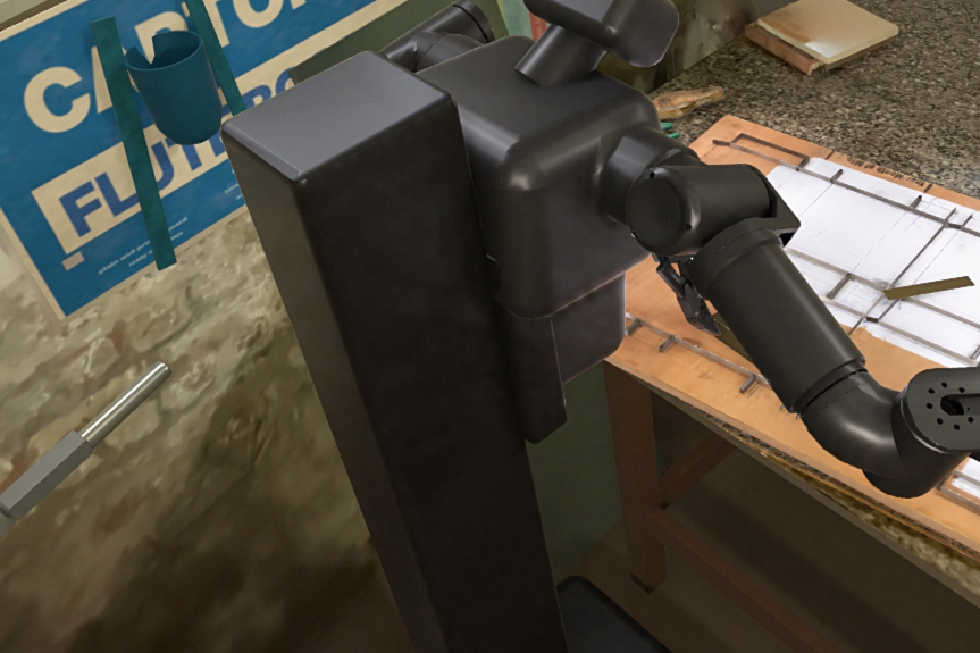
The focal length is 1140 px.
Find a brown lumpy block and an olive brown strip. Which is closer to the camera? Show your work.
Brown lumpy block: pixel (663, 105), depth ≈ 203.3 cm
Olive brown strip: pixel (896, 293), depth ≈ 161.5 cm
Compare the depths: 161.5 < 203.3
Closer: olive brown strip
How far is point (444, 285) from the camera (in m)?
1.14
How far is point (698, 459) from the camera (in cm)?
239.5
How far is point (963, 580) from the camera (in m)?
1.29
